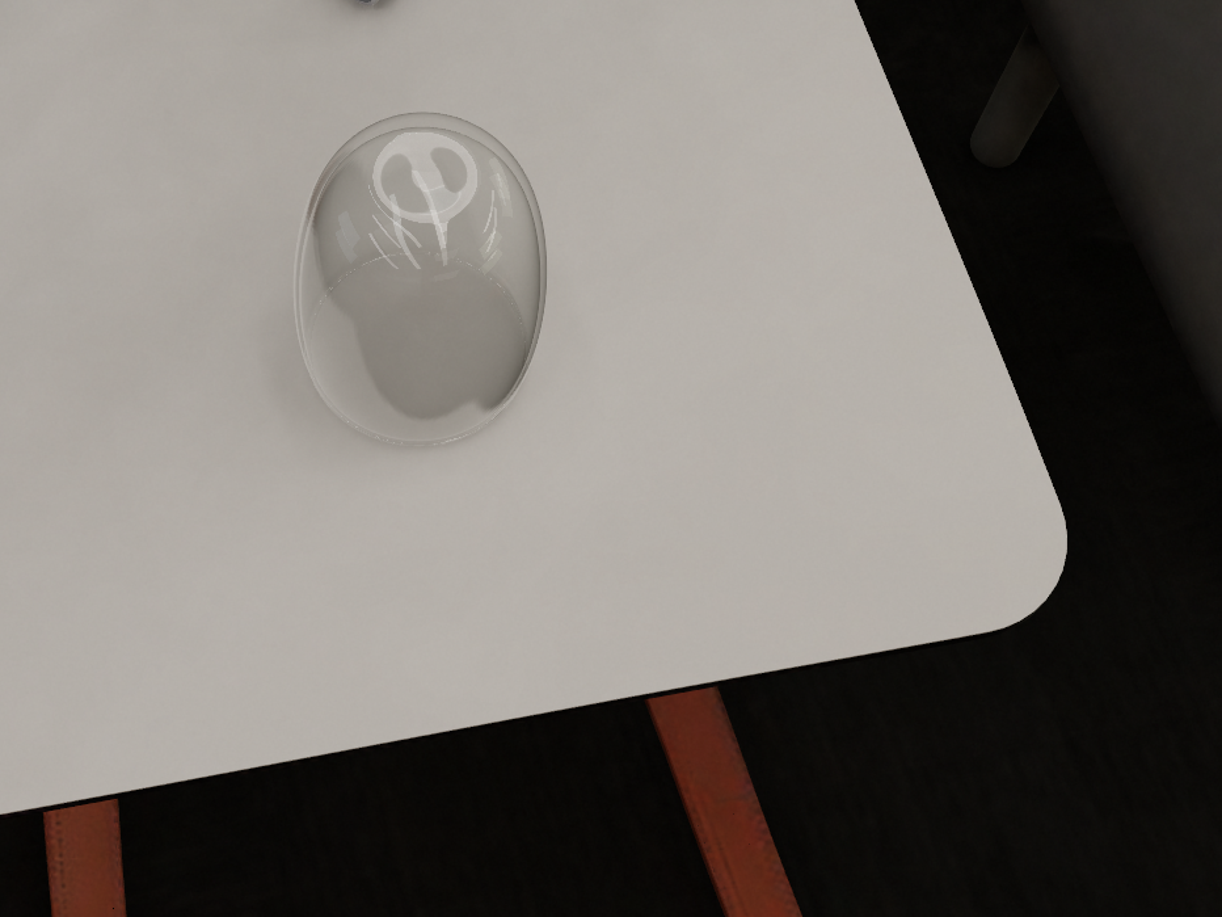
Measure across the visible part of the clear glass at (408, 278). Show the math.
Physical size ≈ 8.5 cm
Edges: (293, 278), (547, 278)
Size in pixels = 547 - 293 = 254 px
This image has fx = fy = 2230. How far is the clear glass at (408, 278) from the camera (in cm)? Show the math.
Distance from the camera = focal length · physical size / size in pixels = 2230 · 8.5 / 254 = 74.6 cm
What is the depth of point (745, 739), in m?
1.395
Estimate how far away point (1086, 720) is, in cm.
140.3
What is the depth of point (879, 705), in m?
1.407
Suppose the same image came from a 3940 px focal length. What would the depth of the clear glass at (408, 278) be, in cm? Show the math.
Distance from the camera = focal length · physical size / size in pixels = 3940 · 8.5 / 254 = 131.9 cm
